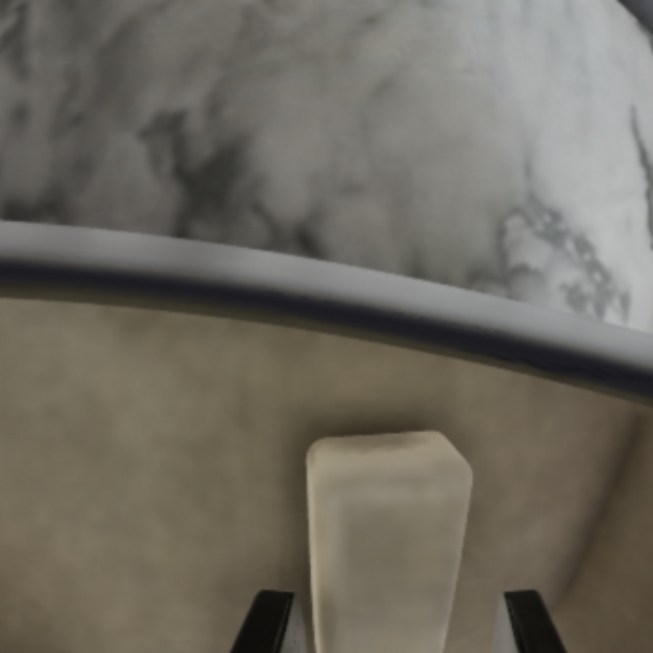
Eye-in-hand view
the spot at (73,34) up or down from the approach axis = up
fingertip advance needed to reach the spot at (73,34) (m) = 0.01
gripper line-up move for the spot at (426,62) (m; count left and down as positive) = (-0.01, -0.11)
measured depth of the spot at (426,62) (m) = 0.10
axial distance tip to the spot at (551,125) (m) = 0.05
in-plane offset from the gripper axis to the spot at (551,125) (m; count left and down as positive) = (-0.04, -0.10)
